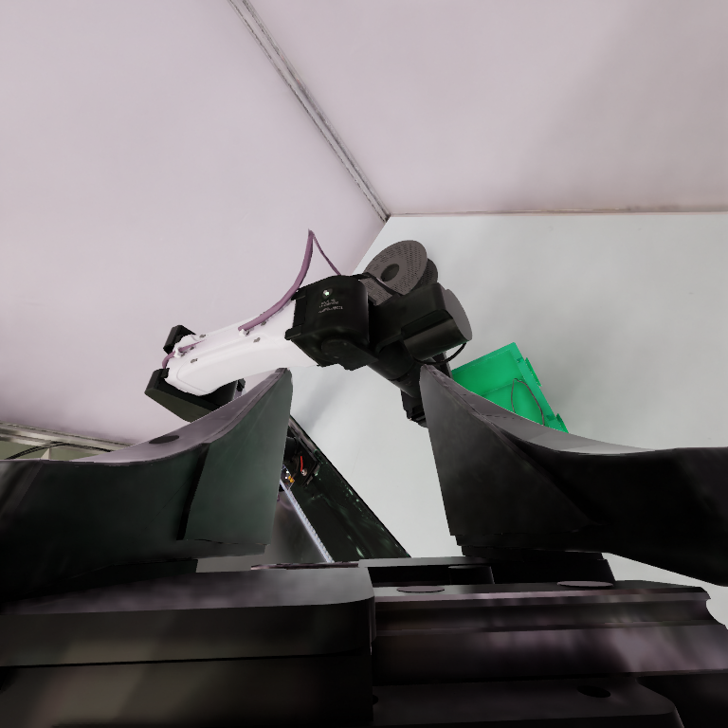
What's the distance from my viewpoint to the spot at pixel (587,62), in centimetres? Measured from the camera, the spot at pixel (587,62) is 38.8 centimetres away.
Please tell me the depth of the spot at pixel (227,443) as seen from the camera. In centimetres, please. From the viewpoint of this photo, the spot at pixel (227,443) is 7.5 centimetres away.
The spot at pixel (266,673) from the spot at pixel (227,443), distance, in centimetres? A straight line from the spot at pixel (266,673) to the spot at pixel (227,443) would be 6.0 centimetres long.
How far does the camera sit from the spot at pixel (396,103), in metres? The spot at pixel (396,103) has a depth from the camera of 0.605 metres.
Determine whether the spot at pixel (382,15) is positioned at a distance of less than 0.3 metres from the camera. No
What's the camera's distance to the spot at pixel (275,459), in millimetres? The spot at pixel (275,459) lies at roughly 117 millimetres from the camera.
